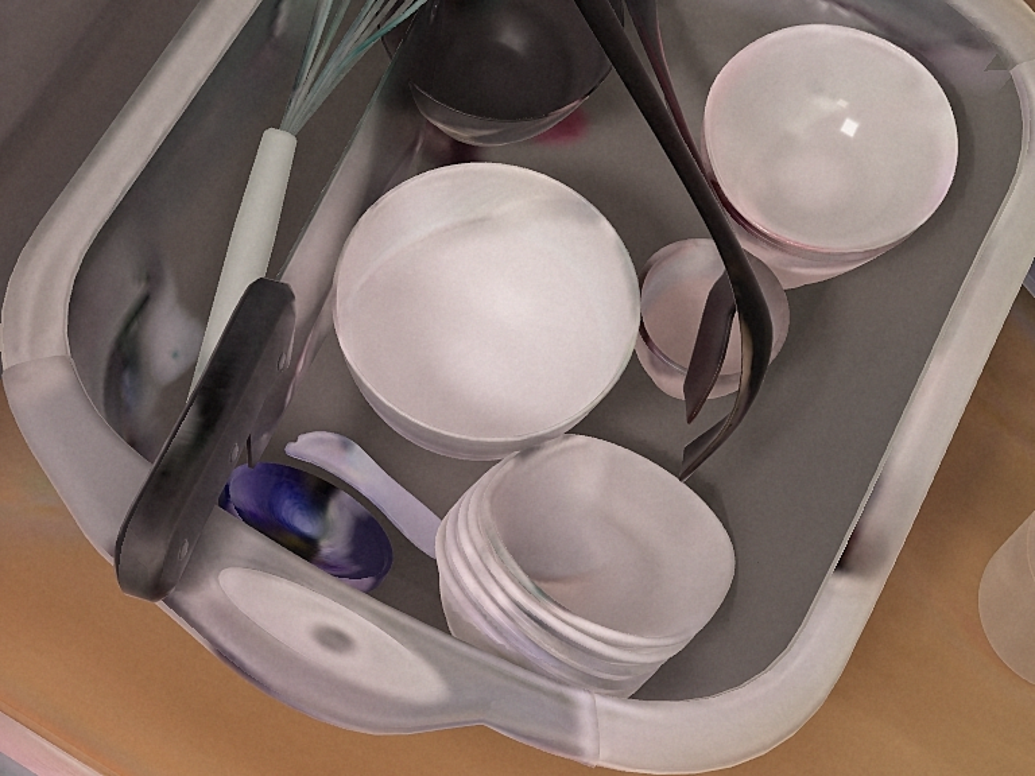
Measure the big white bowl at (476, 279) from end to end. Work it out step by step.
Actual span ≈ 10.4 cm
Opposite edges: (376, 200), (588, 413)
Span in the image = √((588 - 376)² + (413 - 200)²) = 301 px
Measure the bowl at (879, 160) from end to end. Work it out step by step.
Actual span ≈ 9.0 cm
Opposite edges: (705, 138), (958, 138)
Span in the image = 958 - 705 = 253 px
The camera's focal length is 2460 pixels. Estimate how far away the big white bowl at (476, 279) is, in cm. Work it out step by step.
Distance = focal length · actual span / span in the image = 2460 · 10.4 / 301 = 85.0 cm
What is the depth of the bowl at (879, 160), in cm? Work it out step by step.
Distance = focal length · actual span / span in the image = 2460 · 9.0 / 253 = 87.5 cm
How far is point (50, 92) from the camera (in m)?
0.83
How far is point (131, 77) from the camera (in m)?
0.91
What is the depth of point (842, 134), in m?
0.90
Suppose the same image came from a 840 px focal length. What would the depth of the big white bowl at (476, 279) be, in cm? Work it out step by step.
Distance = focal length · actual span / span in the image = 840 · 10.4 / 301 = 29.0 cm
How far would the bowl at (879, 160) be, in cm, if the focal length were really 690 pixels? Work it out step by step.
Distance = focal length · actual span / span in the image = 690 · 9.0 / 253 = 24.5 cm
